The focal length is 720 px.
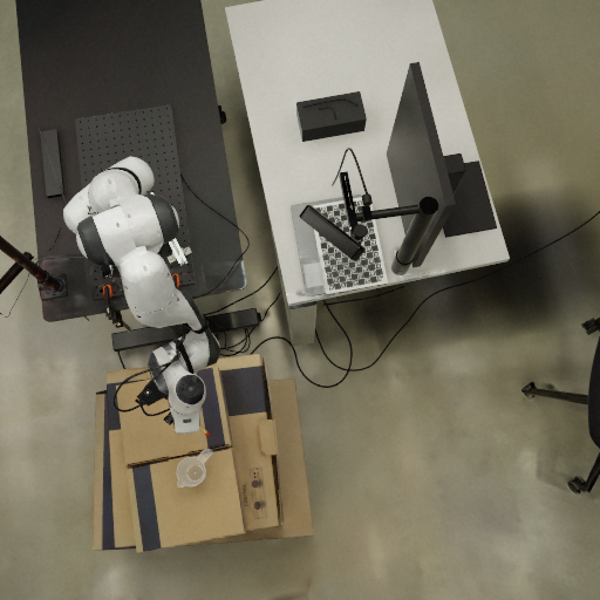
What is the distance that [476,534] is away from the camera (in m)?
2.751

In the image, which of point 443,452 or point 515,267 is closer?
point 443,452

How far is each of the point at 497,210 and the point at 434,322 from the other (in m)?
0.579

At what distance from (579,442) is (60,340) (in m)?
2.137

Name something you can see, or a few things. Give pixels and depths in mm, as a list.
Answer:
- screen (408,147): 2026 mm
- clear plastic cup (193,468): 2123 mm
- flat grey slab (302,231): 2290 mm
- cardboard box (154,509): 2093 mm

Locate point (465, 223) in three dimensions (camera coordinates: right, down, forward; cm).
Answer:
(53.2, -24.6, 229.4)

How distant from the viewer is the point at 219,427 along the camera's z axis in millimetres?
2161

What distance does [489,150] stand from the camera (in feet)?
10.360

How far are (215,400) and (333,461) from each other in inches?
32.24

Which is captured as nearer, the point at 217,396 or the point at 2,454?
the point at 217,396

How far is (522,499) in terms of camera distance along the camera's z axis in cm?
278.3

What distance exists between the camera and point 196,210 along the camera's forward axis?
2233mm

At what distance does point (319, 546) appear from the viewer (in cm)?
274.3

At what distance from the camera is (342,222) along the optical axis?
7.523ft

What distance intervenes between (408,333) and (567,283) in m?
0.710

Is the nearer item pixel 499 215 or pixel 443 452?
pixel 443 452

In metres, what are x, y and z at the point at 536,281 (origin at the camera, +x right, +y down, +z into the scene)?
(0.992, -0.076, 3.005)

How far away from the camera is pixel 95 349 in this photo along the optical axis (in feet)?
9.646
